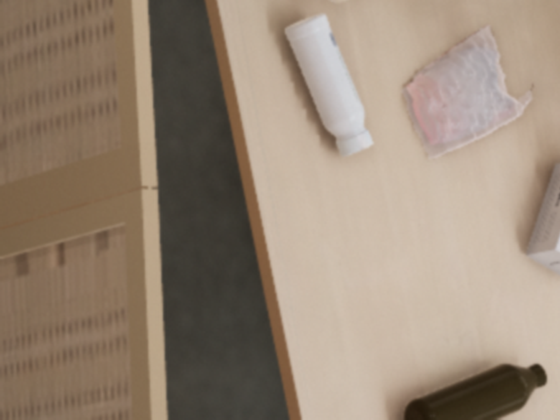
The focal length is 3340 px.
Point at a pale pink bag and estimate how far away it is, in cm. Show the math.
Location: (438, 99)
Edges: (437, 57), (486, 134)
Span in the image = √((486 − 437)² + (134 − 57)²) = 91 px
Real span ≈ 11.4 cm
Depth = focal length × real span ÷ span in the image = 3340 × 11.4 ÷ 91 = 418.4 cm
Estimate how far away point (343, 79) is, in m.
3.979
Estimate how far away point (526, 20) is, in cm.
422.6
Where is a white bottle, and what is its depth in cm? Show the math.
Location: (350, 109)
Edges: (303, 19), (352, 136)
Span in the image = √((352 − 303)² + (136 − 19)²) = 127 px
Real span ≈ 15.1 cm
Depth = focal length × real span ÷ span in the image = 3340 × 15.1 ÷ 127 = 397.1 cm
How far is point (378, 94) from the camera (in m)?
4.070
